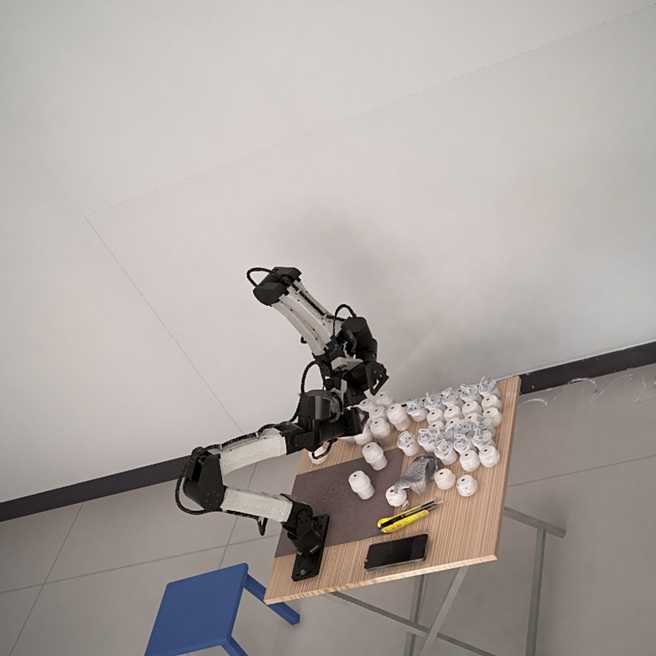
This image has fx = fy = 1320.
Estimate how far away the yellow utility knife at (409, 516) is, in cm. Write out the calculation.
True span ≈ 15.1 cm
Opposite edges: (378, 528), (437, 507)
Span in pixels = √((437 − 378)² + (528 − 507)²) = 63 px
Depth = focal length × true span ÷ span in pixels = 1320 × 15.1 ÷ 63 = 316.4 cm
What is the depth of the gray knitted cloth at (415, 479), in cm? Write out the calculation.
True span ≈ 11.4 cm
Opposite edges: (405, 492), (435, 457)
Span in pixels = √((435 − 405)² + (492 − 457)²) = 46 px
Depth = focal length × true span ÷ span in pixels = 1320 × 11.4 ÷ 46 = 327.1 cm
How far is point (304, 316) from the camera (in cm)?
353.0
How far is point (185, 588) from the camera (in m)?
3.808
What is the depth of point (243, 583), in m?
3.714
